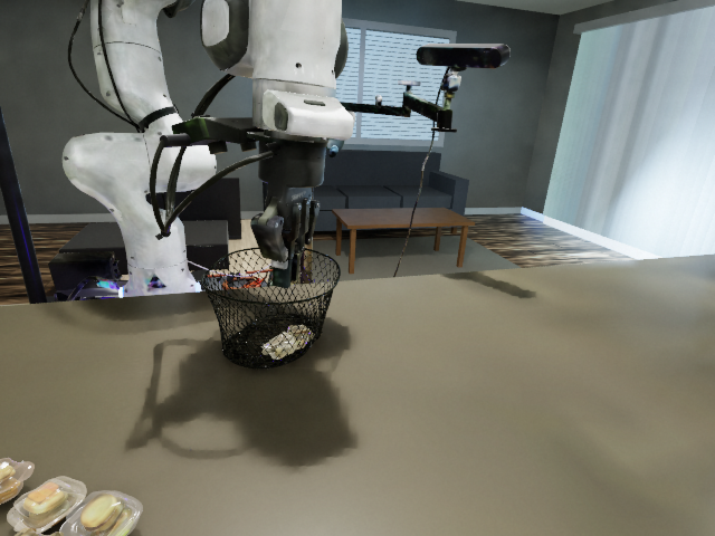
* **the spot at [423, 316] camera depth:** 688 millimetres
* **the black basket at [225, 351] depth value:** 547 millimetres
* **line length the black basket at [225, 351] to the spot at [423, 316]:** 322 millimetres
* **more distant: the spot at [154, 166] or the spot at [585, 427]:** The spot at [585, 427]
